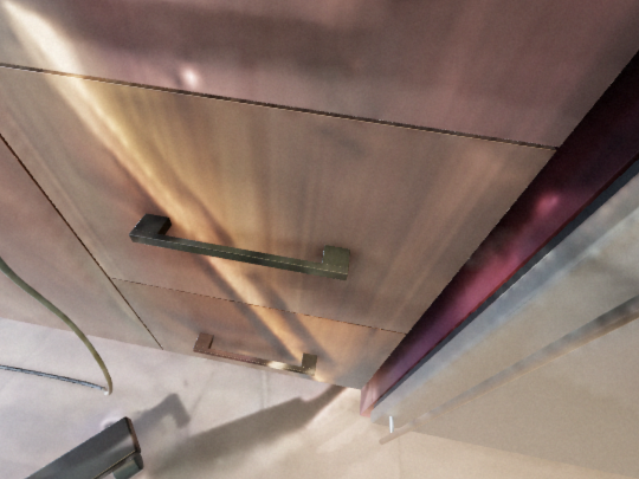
The real-world distance between the drawer at 303,174 and the spot at pixel 575,189 is approximately 19 centimeters.
Out of the spot at pixel 187,303 and the spot at pixel 212,250, closest to the camera is the spot at pixel 212,250.
Along the camera's viewing axis, the spot at pixel 157,271 is 36 centimeters out.
The estimated distance from the spot at pixel 157,271 to the spot at pixel 212,250 is 15 centimeters.
Relative to the camera, the drawer at 303,174 sits at a depth of 23 centimeters.
Seen from the camera, the spot at pixel 583,438 lies further off than the spot at pixel 354,207 by about 17 centimeters.
Ranking the spot at pixel 575,189 and the spot at pixel 342,2 by depth, the farther comes out as the spot at pixel 575,189.
